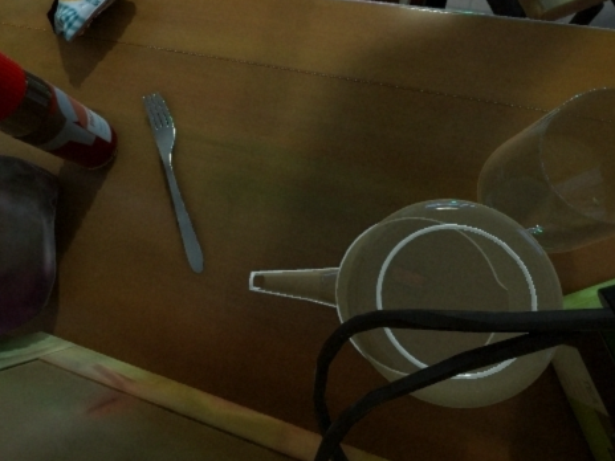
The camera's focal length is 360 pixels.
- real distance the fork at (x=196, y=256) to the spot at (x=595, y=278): 32 centimeters.
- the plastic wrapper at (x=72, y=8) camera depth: 35 centimeters.
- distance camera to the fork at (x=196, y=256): 32 centimeters.
